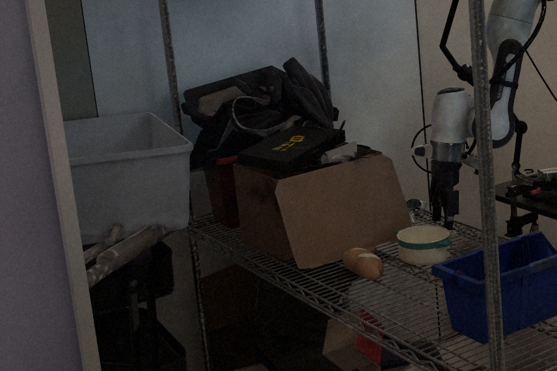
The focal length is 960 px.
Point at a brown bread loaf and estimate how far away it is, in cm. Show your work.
Position in the image: (357, 264)
Endpoints: (357, 274), (370, 251)
Apparent size = sqrt((370 - 357)**2 + (274 - 251)**2) = 26 px
True size ~ 6.1 cm
Distance from the camera = focal length * true size / apparent size = 960 * 6.1 / 26 = 225.2 cm
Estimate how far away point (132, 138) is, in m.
2.68
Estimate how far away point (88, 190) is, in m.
2.26
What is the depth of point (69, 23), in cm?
258.9
